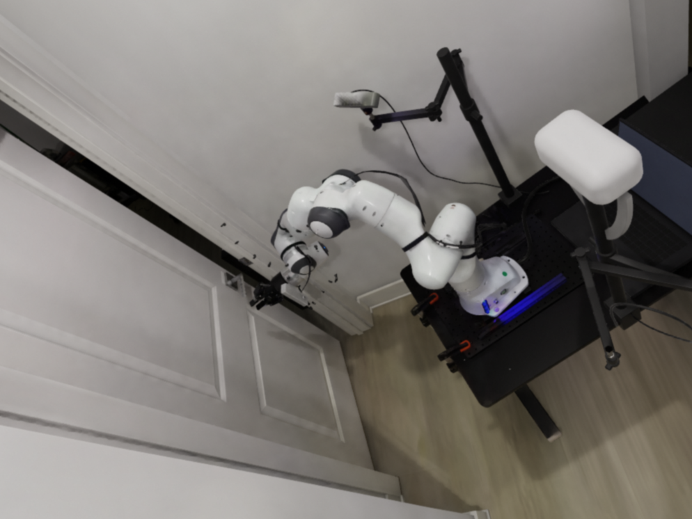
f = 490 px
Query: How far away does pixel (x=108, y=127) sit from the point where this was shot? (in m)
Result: 1.44 metres.
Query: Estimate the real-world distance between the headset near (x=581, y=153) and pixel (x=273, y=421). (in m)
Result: 1.41 metres.
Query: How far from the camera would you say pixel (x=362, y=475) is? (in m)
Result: 1.96 metres.
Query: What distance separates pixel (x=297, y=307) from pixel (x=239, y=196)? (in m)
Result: 1.26 metres.
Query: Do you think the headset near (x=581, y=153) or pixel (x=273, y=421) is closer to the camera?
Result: The headset near (x=581, y=153).
